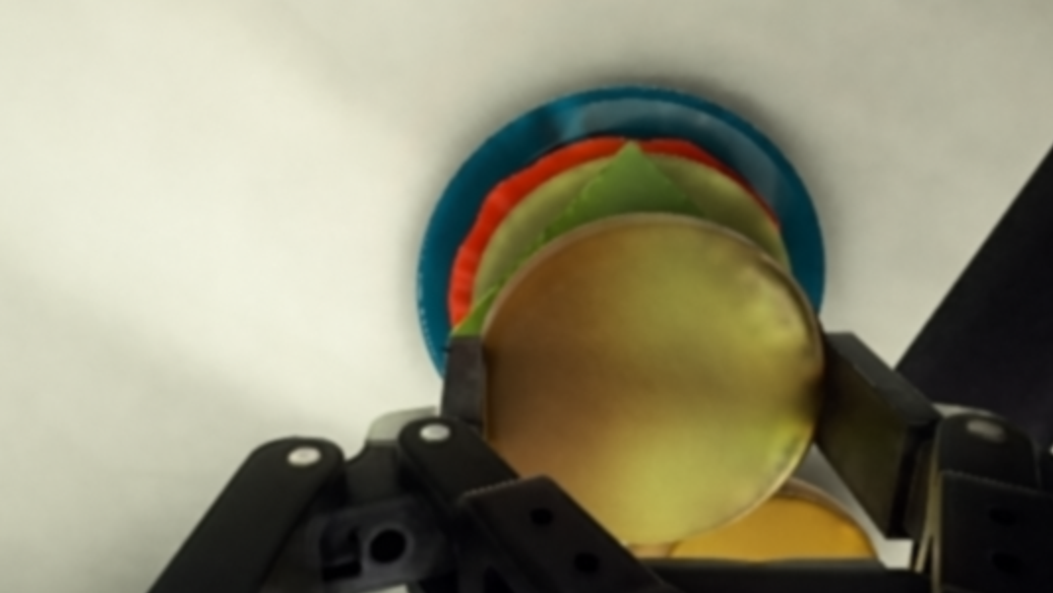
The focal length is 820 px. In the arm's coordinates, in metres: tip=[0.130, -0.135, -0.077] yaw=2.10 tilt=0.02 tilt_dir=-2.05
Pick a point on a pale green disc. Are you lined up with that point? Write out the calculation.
Pale green disc: at (518, 231)
Where the gripper would land: (631, 349)
Error right in the image ~ -0.024 m
Error up in the image ~ 0.026 m
Image right, in the arm's axes = (cos(yaw), sin(yaw)) = (cos(2.10), sin(2.10)) = (-0.505, 0.863)
Image up, in the arm's axes = (-sin(yaw), cos(yaw)) = (-0.863, -0.505)
Move = error right * image right + error up * image up = -0.024 * (-0.505, 0.863) + 0.026 * (-0.863, -0.505) = (-0.010, -0.034) m
Target = tip + move = (0.130, -0.135) + (-0.010, -0.034) = (0.120, -0.169) m
Distance to move = sqrt((-0.010)**2 + (-0.034)**2) = 0.035 m
Lined up (within 0.02 m)? 0.035 >= 0.02, so no
